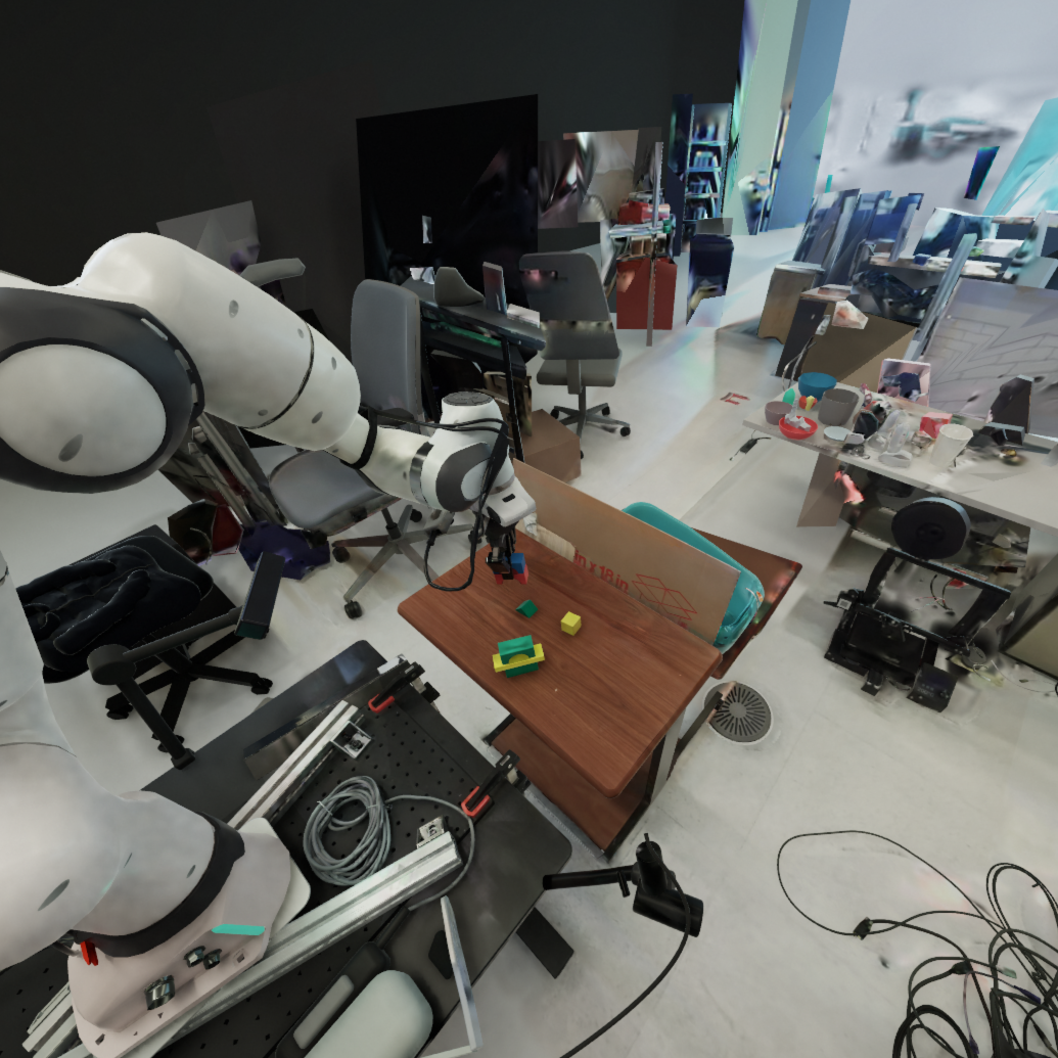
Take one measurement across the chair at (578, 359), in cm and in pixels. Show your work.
Actual size: about 94.9 cm
Edge pixels: (561, 251), (588, 420)
Size in pixels = sqrt((588 - 561)^2 + (420 - 251)^2) = 171 px
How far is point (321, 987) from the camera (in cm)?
55.3
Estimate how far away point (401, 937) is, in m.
0.59
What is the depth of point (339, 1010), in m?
0.52
